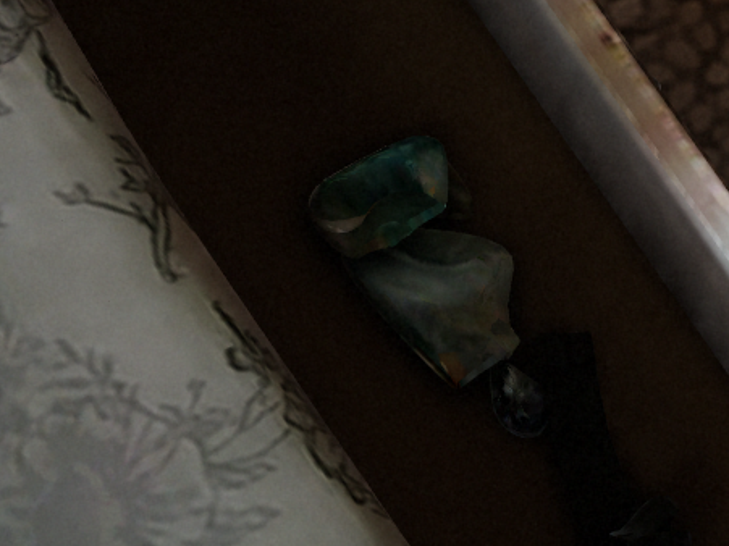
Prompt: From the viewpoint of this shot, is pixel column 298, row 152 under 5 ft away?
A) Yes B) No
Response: B

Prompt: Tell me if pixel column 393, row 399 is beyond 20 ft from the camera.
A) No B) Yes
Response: A

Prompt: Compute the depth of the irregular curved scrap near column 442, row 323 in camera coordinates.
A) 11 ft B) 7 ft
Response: B

